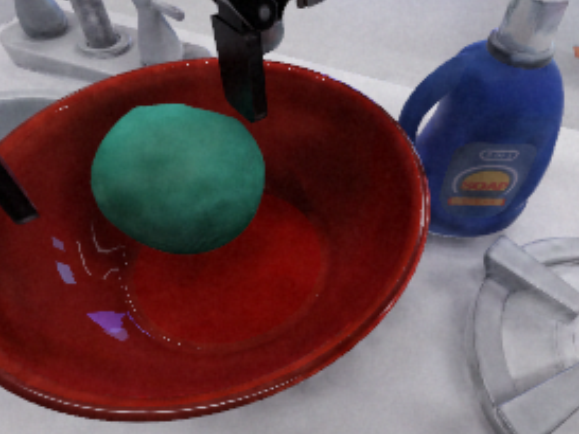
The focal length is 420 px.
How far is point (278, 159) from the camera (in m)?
0.212
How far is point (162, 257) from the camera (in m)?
0.185
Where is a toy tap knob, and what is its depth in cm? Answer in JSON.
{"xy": [166, 41], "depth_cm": 27.6}
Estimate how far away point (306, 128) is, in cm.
20.4
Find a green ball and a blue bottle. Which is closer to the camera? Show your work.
Green ball: pixel (204, 168), depth ≈ 14.9 cm
Blue bottle: pixel (495, 132), depth ≈ 17.3 cm
Depths: 14.9 < 17.3
Closer to the camera: green ball
